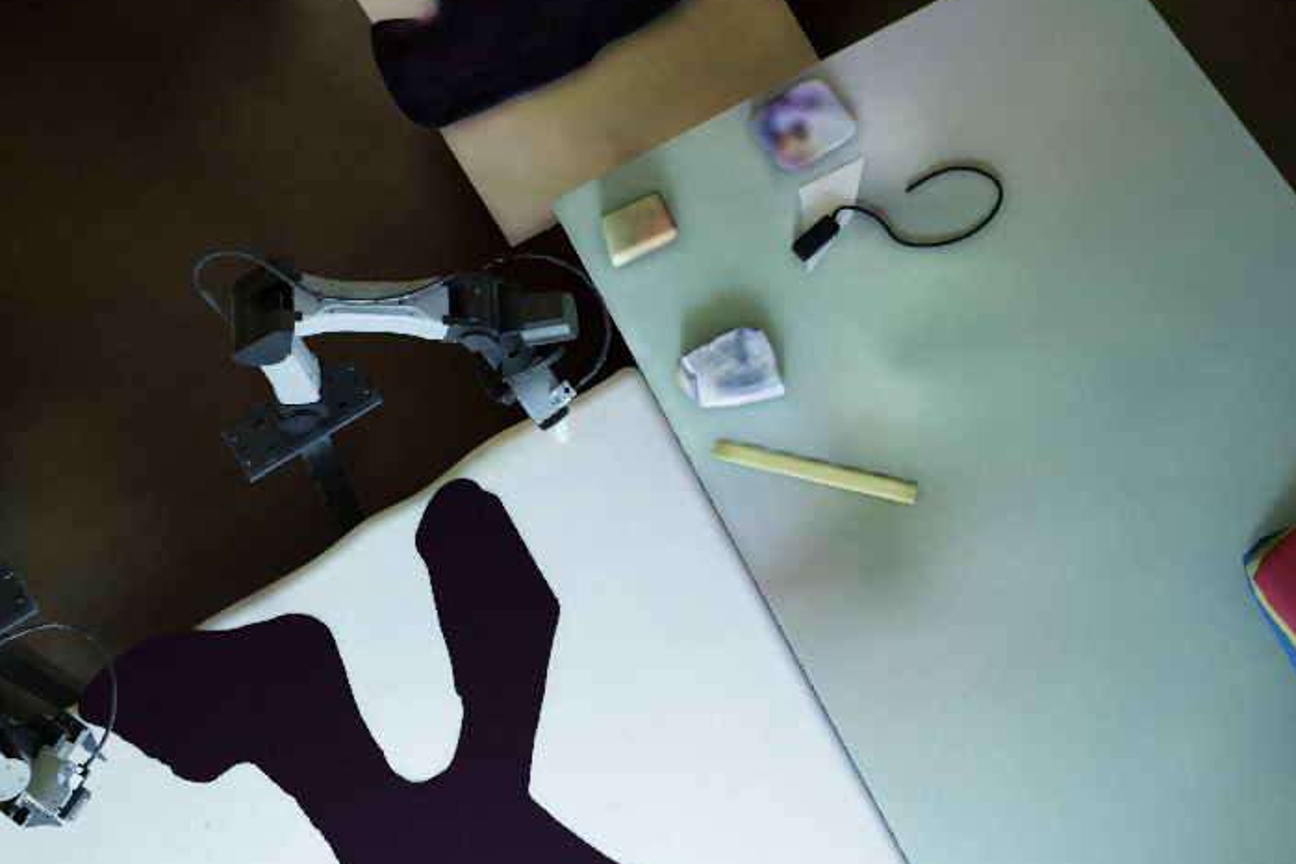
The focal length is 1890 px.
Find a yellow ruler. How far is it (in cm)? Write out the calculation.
Location: (735, 451)
Endpoints: (714, 448), (915, 494)
Size in the image = √((915 − 714)² + (494 − 448)²) = 206 px
Actual size ≈ 27.5 cm
Depth = focal length × actual size / size in the image = 1890 × 27.5 / 206 = 252.3 cm
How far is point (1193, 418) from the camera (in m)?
2.536
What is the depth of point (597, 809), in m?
2.426
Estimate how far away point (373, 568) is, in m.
2.532
